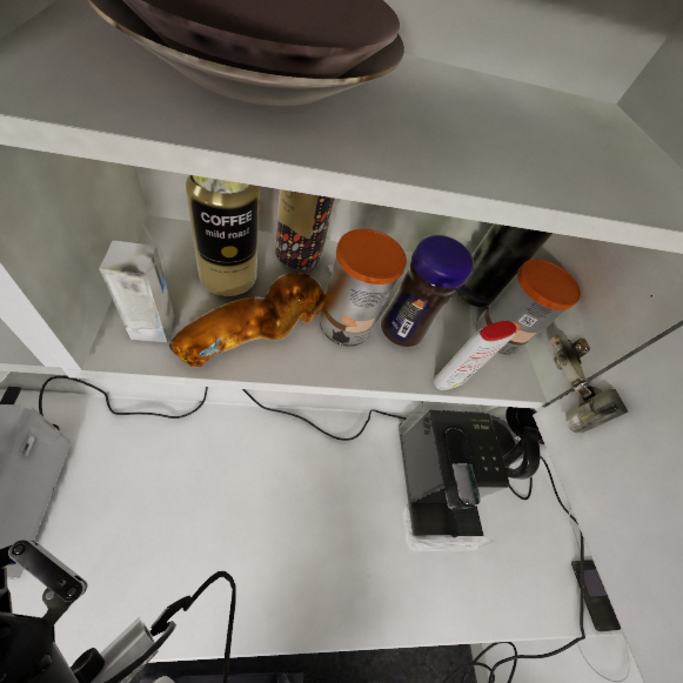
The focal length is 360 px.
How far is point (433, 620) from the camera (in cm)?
88.6
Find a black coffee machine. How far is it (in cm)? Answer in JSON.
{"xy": [450, 464], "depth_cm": 86.8}
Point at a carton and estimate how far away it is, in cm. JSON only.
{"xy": [138, 279], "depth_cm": 33.6}
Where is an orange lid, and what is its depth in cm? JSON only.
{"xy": [355, 247], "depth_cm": 38.6}
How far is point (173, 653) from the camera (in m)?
0.765
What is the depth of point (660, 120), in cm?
37.0
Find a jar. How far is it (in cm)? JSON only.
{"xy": [222, 236], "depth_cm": 39.5}
